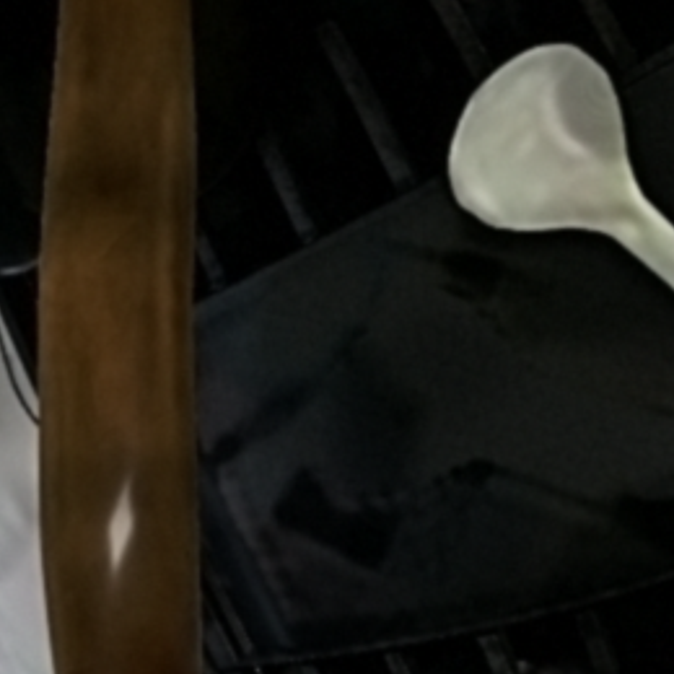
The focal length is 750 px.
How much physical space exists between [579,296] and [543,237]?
0.032m

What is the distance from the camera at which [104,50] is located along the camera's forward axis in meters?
0.085

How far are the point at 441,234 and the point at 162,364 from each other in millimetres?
268

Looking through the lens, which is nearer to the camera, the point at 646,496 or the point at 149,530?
the point at 149,530

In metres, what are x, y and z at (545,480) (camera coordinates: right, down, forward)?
(0.104, 0.072, 0.359)

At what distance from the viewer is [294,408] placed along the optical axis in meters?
0.404

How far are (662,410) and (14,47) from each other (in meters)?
0.397

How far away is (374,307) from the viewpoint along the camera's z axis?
1.219ft

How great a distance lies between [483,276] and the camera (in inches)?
13.63

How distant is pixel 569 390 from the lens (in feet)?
1.128

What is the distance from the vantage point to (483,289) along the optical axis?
348 millimetres

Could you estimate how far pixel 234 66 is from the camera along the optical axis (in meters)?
0.307

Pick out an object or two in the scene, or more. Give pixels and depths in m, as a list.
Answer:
- white ladle [524,169]: 0.320 m

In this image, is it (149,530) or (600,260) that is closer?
(149,530)

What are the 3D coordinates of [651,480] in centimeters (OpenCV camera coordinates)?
(15.3, 7.2, 33.8)

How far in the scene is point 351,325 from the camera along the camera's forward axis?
0.379 meters

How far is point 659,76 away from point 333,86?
181mm
